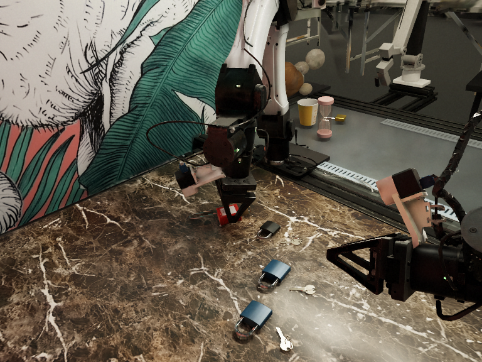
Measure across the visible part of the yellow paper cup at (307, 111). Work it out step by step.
True span ≈ 8.9 cm
Opposite edges: (307, 98), (307, 125)
Apparent span = 125 − 98 = 27 px
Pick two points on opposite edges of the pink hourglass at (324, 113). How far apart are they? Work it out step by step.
True span ≈ 11.8 cm
Opposite edges: (324, 138), (325, 96)
Apparent span = √((325 − 324)² + (138 − 96)²) = 42 px
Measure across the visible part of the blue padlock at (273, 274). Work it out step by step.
True span ≈ 3.8 cm
Opposite edges: (264, 267), (281, 281)
Apparent span = √((281 − 264)² + (281 − 267)²) = 22 px
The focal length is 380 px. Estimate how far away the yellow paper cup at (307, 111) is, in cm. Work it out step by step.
Distance from the camera = focal length × true span ÷ apparent span = 380 × 8.9 ÷ 27 = 125.3 cm
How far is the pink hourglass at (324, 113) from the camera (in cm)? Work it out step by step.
Distance from the camera = focal length × true span ÷ apparent span = 380 × 11.8 ÷ 42 = 106.8 cm
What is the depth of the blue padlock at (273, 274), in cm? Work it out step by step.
Distance from the camera = focal length × true span ÷ apparent span = 380 × 3.8 ÷ 22 = 65.6 cm
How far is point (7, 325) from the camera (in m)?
0.60
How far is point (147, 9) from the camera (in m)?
0.95
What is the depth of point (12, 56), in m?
0.79
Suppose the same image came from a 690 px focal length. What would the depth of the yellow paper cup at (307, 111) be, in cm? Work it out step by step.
Distance from the camera = focal length × true span ÷ apparent span = 690 × 8.9 ÷ 27 = 227.4 cm
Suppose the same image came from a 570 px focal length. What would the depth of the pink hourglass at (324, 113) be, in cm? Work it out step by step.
Distance from the camera = focal length × true span ÷ apparent span = 570 × 11.8 ÷ 42 = 160.1 cm
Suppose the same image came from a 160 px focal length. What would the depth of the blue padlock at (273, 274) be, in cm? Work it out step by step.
Distance from the camera = focal length × true span ÷ apparent span = 160 × 3.8 ÷ 22 = 27.6 cm
